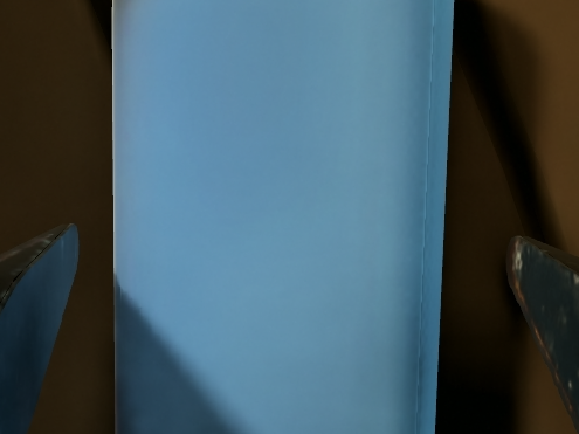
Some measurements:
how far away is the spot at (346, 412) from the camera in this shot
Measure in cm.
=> ~10.9 cm
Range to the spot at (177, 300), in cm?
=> ~11.2 cm
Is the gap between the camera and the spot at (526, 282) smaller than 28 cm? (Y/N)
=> Y
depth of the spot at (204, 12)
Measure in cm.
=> ~10.7 cm
